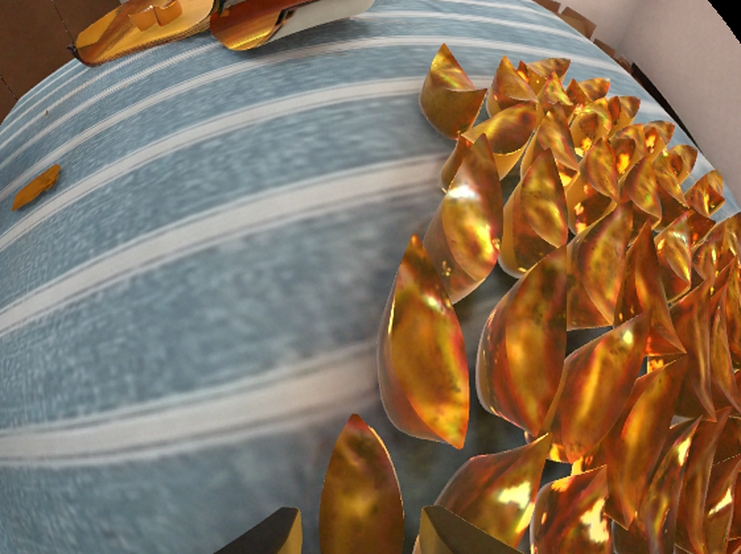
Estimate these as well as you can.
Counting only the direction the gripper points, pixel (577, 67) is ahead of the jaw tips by 12.6 cm.
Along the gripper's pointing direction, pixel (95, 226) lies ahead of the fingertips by 6.8 cm.
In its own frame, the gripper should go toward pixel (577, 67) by 21.4 cm to the right and 27.8 cm up.
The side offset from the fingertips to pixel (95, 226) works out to 13.9 cm to the left.
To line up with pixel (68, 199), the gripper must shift left.
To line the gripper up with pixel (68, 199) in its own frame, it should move 18.3 cm to the left and 11.9 cm up.
